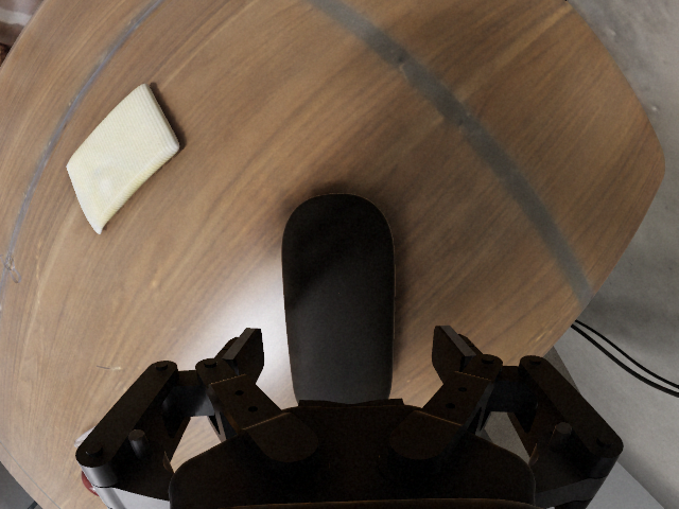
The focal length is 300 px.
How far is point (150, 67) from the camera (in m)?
0.181
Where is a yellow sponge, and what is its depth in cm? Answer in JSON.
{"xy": [109, 182], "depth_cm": 18.0}
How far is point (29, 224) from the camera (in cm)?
19.9
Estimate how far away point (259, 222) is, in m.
0.201
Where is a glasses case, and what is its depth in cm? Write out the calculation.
Location: (326, 327)
Endpoints: (283, 298), (394, 298)
Apparent span = 394 − 283 = 111 px
Real span ≈ 6.6 cm
Distance = focal length × real span / apparent span = 300 × 6.6 / 111 = 17.8 cm
